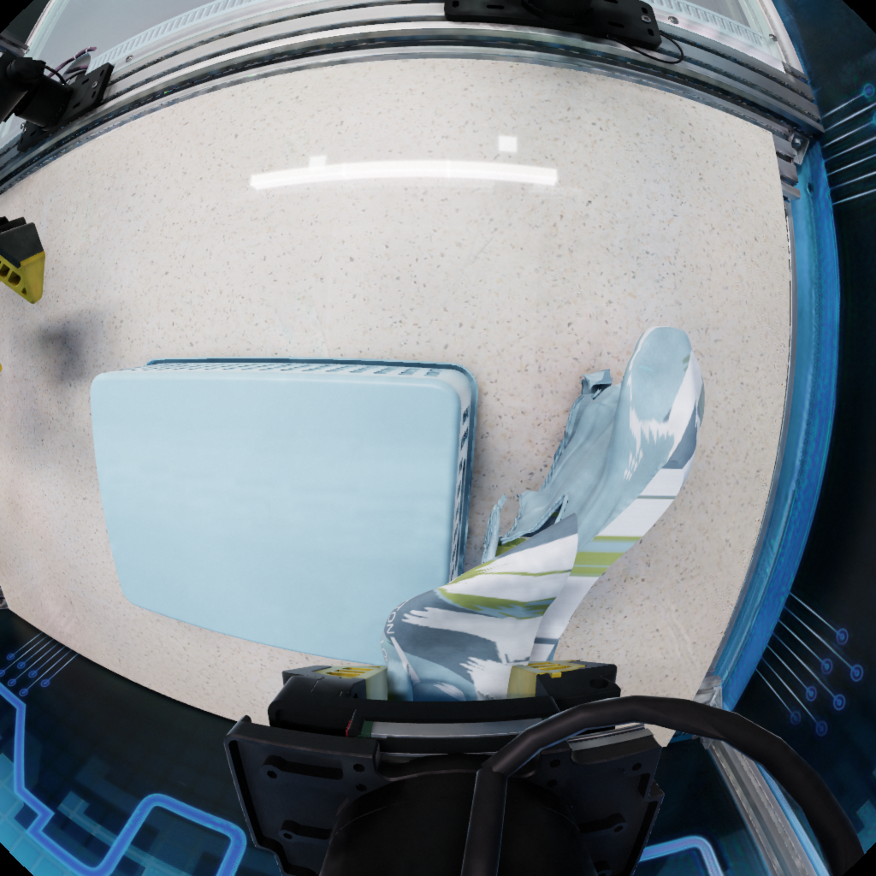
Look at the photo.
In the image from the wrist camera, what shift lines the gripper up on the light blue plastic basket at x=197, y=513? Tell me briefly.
Approximately 162 mm to the left and 63 mm up.

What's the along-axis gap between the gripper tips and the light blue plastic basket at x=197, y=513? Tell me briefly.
Around 70 mm to go.

